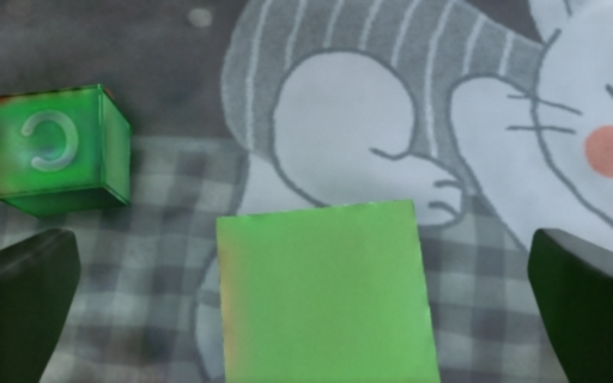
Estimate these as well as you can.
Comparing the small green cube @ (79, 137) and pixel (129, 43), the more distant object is pixel (129, 43).
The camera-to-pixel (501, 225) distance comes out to 194 mm.
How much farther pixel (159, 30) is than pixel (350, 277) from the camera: 70 mm.
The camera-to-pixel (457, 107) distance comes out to 205 mm.
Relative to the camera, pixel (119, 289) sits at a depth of 185 mm.
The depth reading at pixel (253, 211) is 193 mm.
